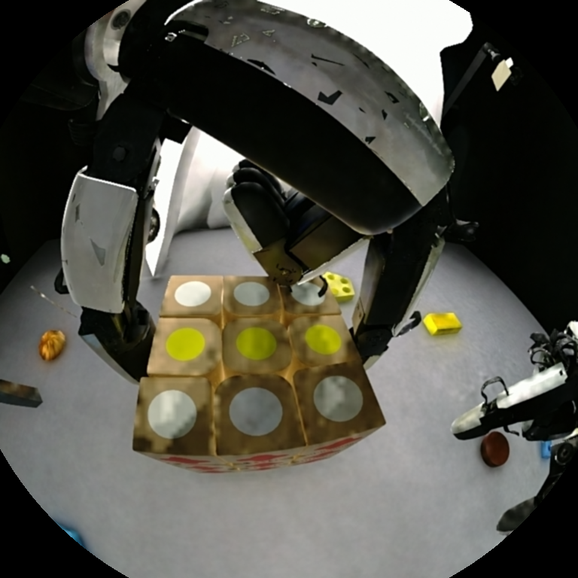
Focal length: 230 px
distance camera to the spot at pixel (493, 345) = 26.0 centimeters
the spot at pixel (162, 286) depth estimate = 26.7 centimeters
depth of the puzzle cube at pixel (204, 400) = 6.8 centimeters
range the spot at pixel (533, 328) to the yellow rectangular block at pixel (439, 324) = 39.1 centimeters
